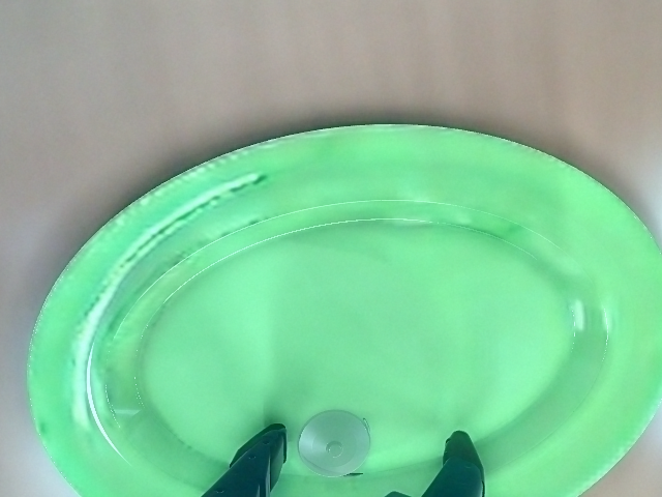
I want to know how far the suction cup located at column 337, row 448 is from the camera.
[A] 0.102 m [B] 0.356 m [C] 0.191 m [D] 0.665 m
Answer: [C]
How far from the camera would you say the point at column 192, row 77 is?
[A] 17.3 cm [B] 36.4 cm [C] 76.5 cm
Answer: [A]
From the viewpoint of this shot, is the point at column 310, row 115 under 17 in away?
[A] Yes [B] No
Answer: [A]
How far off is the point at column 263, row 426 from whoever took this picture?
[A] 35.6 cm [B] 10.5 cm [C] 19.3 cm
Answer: [C]
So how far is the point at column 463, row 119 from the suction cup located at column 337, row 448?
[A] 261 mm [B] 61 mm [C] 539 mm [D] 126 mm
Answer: [D]
